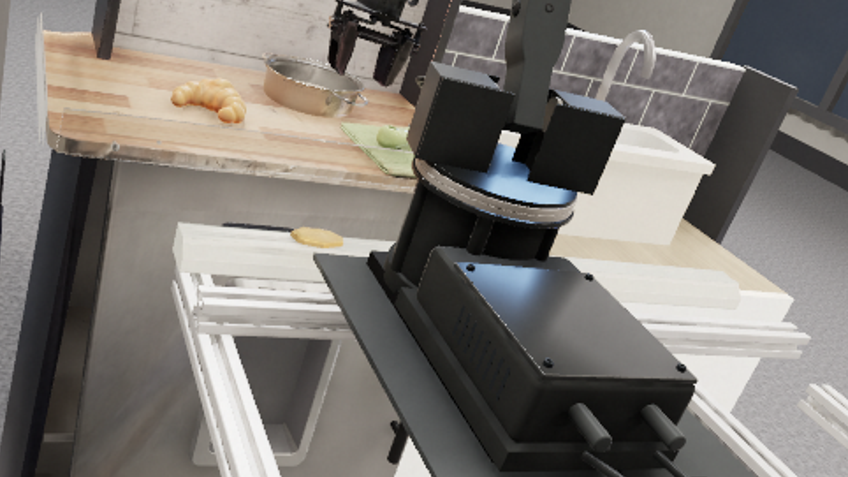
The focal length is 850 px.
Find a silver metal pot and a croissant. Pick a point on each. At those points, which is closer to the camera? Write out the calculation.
Silver metal pot: pixel (292, 76), depth ≈ 84.8 cm
Croissant: pixel (227, 99), depth ≈ 70.4 cm
Depths: 70.4 < 84.8
Answer: croissant
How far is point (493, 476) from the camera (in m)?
0.381
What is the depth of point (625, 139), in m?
1.070
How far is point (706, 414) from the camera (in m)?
0.532
